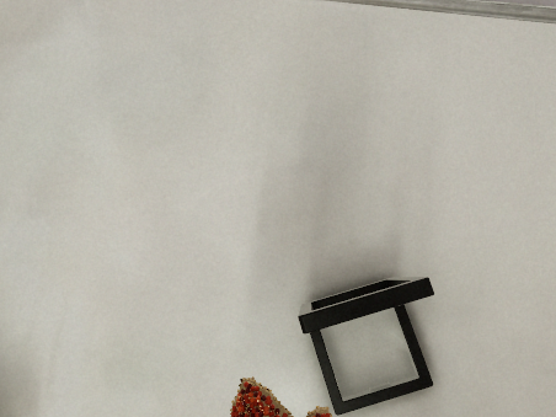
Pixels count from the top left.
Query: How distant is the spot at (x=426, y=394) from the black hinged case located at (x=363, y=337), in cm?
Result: The distance is about 6.0 centimeters.
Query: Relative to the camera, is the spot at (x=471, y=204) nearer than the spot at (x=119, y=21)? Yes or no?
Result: yes
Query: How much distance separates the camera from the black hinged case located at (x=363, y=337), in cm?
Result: I'd say 20.9 centimeters.
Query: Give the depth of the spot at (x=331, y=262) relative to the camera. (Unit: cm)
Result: The depth is 23.5 centimeters.
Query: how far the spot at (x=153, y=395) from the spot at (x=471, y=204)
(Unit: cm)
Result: Close to 27.9 centimeters.
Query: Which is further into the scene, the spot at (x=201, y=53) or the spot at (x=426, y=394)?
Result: The spot at (x=201, y=53) sits farther back.
